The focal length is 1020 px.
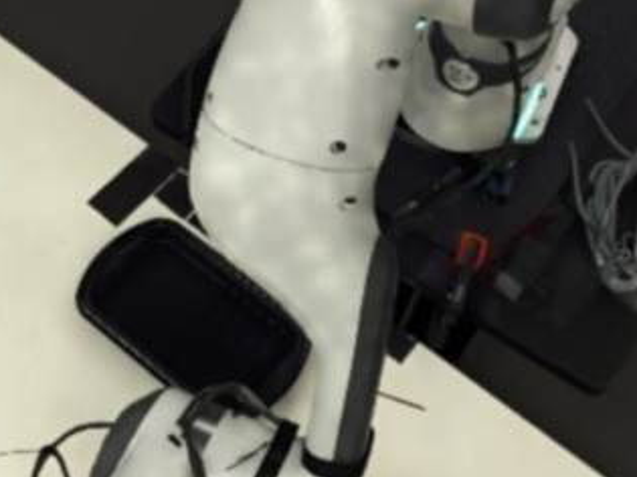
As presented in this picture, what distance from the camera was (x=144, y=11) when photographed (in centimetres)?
228.5

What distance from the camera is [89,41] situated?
2.233 m

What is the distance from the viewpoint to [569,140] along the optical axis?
1237 mm

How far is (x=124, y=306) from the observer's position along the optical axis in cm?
110.6

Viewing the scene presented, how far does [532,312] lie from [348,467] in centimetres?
53.7

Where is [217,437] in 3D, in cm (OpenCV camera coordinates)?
(-6.9, 13.5, 68.4)

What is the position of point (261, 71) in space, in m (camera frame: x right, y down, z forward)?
(-0.032, -0.089, 0.557)

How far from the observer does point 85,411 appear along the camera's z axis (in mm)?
1046

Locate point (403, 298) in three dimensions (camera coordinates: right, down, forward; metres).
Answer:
(0.122, 0.093, 1.589)

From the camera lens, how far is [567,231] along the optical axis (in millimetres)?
1195

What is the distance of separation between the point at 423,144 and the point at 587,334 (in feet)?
0.909

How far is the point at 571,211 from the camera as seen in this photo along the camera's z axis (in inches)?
46.49

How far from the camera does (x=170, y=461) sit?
0.660 m

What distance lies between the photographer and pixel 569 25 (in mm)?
1316
